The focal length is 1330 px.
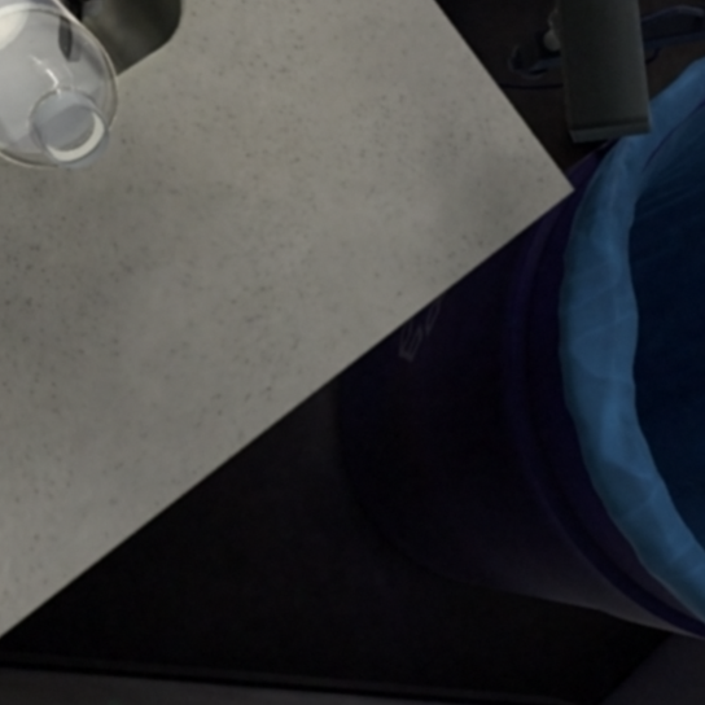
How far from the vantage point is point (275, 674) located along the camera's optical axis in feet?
5.70

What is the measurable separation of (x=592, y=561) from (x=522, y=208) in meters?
0.35

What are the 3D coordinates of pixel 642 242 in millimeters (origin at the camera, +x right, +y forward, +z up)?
(330, 1508, 125)

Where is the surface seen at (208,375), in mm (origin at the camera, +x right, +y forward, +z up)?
(-96, 895, -15)

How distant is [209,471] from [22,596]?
0.458 ft

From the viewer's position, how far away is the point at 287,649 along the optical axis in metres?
1.76

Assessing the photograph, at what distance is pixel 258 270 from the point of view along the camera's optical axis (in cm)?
91.3

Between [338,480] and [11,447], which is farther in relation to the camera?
[338,480]

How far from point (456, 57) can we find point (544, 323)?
0.26m

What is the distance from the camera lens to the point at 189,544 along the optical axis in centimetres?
173.9

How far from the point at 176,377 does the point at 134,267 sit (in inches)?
3.10

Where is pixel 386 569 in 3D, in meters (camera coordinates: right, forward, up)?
(0.046, 1.807, -0.290)

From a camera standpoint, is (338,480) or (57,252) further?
(338,480)

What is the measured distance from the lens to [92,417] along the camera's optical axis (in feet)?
2.86

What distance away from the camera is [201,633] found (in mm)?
1730

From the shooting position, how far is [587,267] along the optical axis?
1032 millimetres

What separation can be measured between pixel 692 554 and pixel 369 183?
0.37 metres

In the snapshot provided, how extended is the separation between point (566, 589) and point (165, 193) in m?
0.63

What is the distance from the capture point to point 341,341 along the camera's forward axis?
923 mm

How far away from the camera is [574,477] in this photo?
3.668ft
